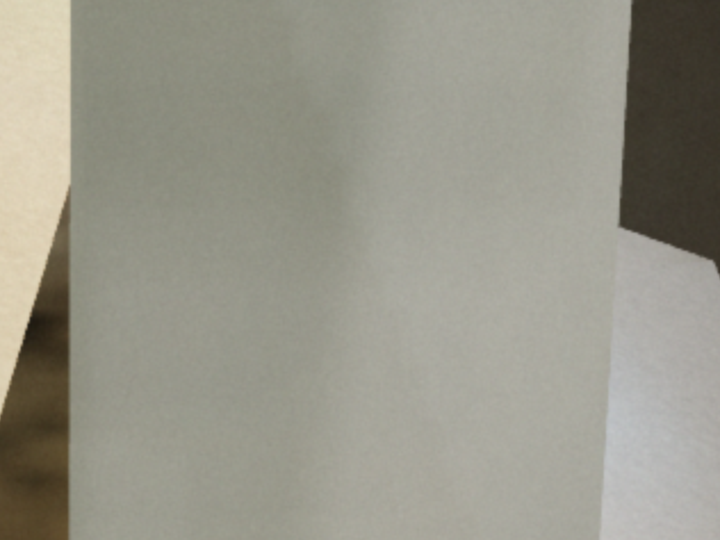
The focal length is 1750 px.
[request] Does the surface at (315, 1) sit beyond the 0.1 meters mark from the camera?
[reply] No
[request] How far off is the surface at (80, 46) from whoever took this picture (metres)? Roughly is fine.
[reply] 0.06 meters
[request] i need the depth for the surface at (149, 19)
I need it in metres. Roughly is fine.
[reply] 0.06 meters
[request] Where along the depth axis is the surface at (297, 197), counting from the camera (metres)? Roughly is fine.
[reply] 0.06 meters
